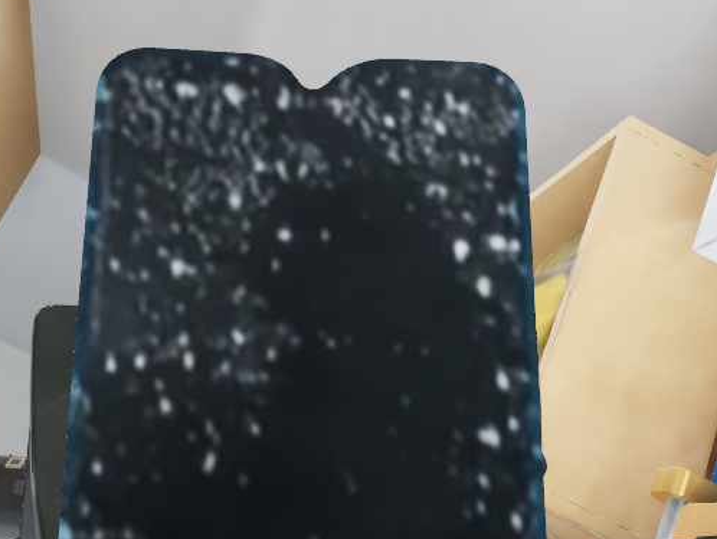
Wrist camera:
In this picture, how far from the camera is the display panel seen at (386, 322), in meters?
about 0.144m
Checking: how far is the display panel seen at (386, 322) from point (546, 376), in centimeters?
about 40.5cm
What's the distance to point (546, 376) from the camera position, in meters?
about 0.532m
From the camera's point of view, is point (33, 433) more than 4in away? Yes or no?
yes
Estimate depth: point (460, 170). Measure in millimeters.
about 154mm
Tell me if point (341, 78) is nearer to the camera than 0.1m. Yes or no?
no
